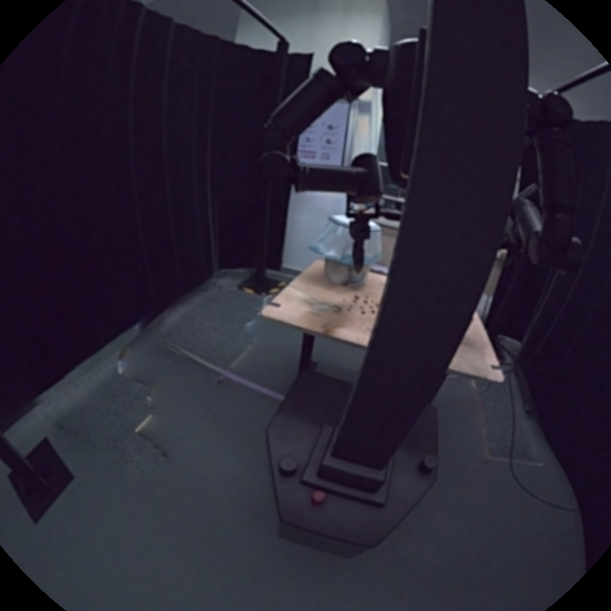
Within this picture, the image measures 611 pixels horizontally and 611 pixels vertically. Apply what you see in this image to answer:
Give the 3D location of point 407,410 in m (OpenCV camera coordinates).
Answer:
(0.196, 0.201, 0.462)

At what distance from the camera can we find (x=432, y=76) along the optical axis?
0.22 meters

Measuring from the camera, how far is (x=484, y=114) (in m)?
0.22

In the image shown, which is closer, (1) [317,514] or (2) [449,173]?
(2) [449,173]

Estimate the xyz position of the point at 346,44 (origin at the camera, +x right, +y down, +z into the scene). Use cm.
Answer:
(8.2, -52.2, 35.0)

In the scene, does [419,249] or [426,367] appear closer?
[419,249]

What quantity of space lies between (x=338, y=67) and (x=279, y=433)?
975mm

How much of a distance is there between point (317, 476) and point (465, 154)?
771mm

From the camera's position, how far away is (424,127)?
0.26 meters

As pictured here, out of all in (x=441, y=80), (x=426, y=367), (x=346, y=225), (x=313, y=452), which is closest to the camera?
(x=441, y=80)

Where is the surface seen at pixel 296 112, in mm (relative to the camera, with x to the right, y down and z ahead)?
(-19, -407, 463)

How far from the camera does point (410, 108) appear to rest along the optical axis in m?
0.31

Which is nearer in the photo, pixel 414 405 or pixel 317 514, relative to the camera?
pixel 414 405

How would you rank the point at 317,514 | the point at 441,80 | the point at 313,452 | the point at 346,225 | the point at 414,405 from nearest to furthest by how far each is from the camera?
1. the point at 441,80
2. the point at 414,405
3. the point at 317,514
4. the point at 313,452
5. the point at 346,225

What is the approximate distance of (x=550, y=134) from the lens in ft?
0.94

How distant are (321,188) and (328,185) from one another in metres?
0.02

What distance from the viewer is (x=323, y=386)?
3.219 ft

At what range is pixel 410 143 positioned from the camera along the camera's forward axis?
0.33 meters

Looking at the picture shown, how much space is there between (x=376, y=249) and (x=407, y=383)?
67.3 cm

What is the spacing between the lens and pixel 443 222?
30.8cm

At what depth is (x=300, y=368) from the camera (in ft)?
4.14

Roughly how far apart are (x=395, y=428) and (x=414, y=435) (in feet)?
1.35

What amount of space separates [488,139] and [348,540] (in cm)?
85.0
